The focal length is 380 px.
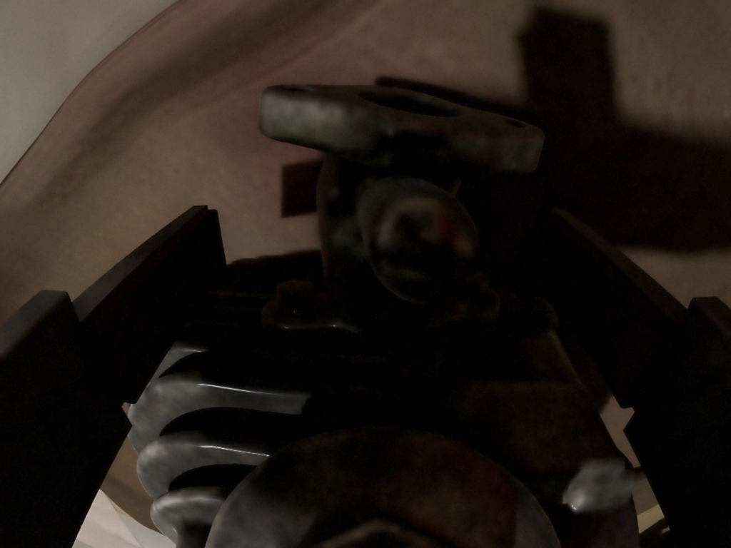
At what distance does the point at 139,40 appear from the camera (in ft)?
0.252

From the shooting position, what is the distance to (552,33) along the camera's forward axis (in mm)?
88

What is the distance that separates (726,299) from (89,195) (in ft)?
0.962

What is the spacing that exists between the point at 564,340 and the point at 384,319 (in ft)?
0.329

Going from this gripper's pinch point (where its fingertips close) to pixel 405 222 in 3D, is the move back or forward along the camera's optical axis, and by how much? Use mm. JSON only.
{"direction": "back", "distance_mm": 44}

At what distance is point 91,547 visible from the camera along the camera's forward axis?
1.369 ft

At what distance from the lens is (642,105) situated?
0.302ft

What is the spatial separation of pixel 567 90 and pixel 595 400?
147 millimetres

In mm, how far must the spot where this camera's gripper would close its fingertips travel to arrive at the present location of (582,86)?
83

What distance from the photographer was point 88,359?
0.041 m

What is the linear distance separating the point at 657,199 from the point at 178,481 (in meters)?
0.172

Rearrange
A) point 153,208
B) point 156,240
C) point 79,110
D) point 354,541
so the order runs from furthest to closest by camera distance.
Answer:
point 153,208 → point 79,110 → point 156,240 → point 354,541

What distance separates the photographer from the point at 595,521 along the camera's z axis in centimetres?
6.3

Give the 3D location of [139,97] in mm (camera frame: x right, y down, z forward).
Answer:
(-70, -54, 93)

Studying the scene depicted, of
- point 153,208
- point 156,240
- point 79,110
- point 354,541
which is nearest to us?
point 354,541

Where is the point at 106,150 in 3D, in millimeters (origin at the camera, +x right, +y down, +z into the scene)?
(-91, -44, 106)

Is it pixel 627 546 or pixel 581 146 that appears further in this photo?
pixel 581 146

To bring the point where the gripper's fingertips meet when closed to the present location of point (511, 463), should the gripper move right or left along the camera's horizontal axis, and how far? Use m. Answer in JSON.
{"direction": "right", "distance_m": 0.027}

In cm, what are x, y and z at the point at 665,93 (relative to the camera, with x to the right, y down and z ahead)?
(10.1, -6.1, 8.8)

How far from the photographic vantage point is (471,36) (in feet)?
0.298

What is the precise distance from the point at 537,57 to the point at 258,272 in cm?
11.5

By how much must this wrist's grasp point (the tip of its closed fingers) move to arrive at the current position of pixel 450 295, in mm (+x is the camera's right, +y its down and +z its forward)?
(7, 11, -41)

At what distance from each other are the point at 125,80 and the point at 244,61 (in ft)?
0.119

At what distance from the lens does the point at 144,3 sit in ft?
0.289

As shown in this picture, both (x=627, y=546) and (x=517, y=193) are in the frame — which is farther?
(x=517, y=193)

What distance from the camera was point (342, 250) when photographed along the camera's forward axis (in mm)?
72

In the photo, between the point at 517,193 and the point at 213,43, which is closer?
the point at 213,43
